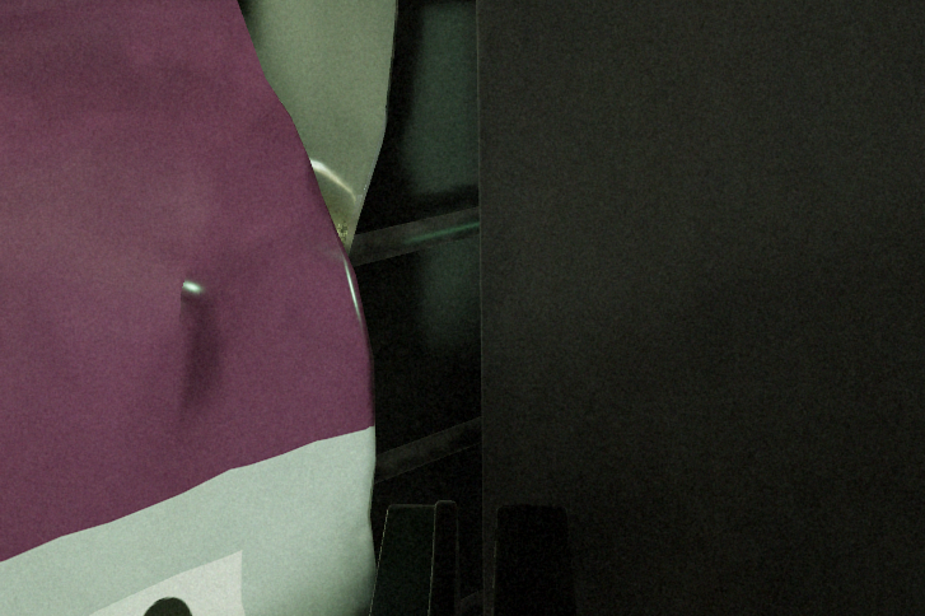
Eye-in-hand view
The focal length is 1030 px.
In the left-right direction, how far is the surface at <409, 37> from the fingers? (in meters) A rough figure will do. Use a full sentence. The left-right offset of the surface at <409, 37> with respect to the end effector is 0.01 meters to the left.
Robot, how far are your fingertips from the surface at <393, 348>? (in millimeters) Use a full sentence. Measured at the fingertips, my distance to the surface at <393, 348> is 71 millimeters.
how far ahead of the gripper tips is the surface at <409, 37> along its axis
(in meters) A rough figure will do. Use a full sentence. Moving straight along its axis, the tool tip reaches the level of the surface at <409, 37> after 0.07 meters.
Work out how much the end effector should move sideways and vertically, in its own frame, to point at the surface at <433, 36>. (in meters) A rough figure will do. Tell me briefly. Move 0.01 meters to the left and 0.04 meters up.
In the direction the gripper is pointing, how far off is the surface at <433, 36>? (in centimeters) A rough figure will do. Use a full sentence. Along the gripper's pointing direction, the surface at <433, 36> lies ahead of the fingertips by 7 centimeters.
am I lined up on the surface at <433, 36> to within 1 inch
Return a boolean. False
